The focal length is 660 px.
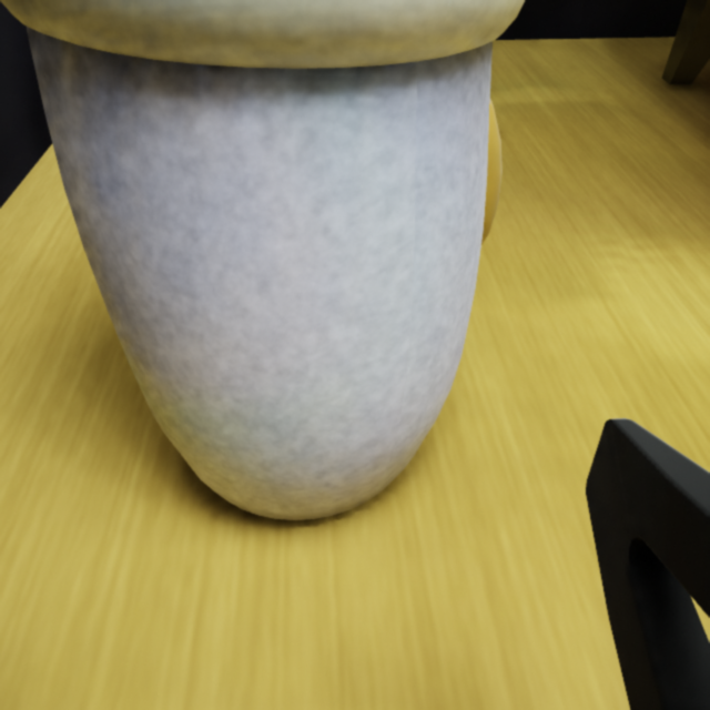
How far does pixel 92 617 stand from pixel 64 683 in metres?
0.015

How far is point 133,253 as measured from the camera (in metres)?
0.130

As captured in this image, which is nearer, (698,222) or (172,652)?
(172,652)

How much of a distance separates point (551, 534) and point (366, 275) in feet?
0.294

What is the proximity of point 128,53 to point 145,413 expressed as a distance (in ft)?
0.401

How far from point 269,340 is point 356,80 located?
0.166 feet

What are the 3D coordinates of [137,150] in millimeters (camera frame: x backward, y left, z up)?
(-119, 39, 37)

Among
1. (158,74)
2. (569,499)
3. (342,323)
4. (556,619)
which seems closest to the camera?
(158,74)

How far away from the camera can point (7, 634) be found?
151 millimetres

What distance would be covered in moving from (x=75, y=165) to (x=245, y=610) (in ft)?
0.343

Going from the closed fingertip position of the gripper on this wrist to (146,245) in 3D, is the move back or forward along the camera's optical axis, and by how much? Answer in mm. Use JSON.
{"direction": "forward", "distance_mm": 36}

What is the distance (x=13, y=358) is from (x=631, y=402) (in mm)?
206

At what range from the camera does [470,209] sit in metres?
0.145

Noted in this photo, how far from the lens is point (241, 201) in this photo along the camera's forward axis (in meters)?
0.119

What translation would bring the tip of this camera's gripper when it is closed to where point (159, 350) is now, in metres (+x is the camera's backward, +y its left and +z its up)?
(-0.050, 0.030, 0.015)

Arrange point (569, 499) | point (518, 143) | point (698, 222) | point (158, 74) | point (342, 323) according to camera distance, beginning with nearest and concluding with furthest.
point (158, 74) → point (342, 323) → point (569, 499) → point (698, 222) → point (518, 143)

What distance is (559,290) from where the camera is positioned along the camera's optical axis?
261 mm

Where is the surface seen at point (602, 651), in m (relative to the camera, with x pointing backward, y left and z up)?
(-0.148, -0.055, -0.066)

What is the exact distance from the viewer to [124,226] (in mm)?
128

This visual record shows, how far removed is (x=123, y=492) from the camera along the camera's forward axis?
18.3cm

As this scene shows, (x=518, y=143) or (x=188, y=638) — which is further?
(x=518, y=143)

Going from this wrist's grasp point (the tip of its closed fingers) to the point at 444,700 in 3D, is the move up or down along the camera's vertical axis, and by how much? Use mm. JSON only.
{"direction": "down", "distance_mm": 58}

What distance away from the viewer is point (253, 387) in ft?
0.452

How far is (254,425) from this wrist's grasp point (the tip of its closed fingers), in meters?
0.054

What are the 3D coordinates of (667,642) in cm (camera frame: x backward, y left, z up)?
(-7.5, -3.5, -3.2)

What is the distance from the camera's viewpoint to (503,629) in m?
0.152

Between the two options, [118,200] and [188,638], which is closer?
[118,200]
